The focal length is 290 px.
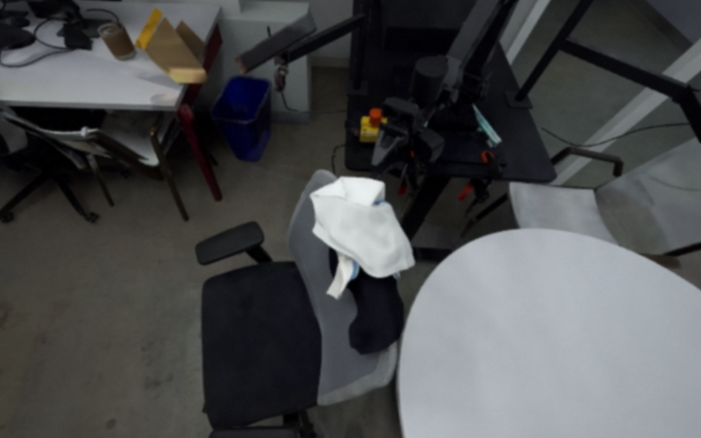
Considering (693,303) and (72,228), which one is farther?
(72,228)

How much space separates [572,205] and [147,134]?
2.03 m

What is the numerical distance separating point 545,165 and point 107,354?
73.10 inches

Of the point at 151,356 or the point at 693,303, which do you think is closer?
the point at 693,303

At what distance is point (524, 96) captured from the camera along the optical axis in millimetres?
1016

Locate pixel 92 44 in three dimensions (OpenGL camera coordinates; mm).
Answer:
(-1178, 796, -1152)

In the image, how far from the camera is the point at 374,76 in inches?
41.67

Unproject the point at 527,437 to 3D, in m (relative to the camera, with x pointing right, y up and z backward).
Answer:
(0.354, -0.449, -0.650)

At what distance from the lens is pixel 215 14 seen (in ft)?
4.42

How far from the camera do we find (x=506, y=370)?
2.331ft

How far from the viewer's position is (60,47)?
109.4cm

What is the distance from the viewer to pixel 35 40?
1.12 metres

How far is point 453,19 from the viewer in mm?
1128

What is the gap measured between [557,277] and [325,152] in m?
1.44

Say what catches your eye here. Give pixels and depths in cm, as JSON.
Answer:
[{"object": "white towel", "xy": [349, 217], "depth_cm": 44.5}, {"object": "office chair", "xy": [271, 333], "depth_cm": 96.0}]

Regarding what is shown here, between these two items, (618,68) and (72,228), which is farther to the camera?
(72,228)

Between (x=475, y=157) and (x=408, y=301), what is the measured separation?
0.86m

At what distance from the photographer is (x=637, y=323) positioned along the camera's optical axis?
0.80m
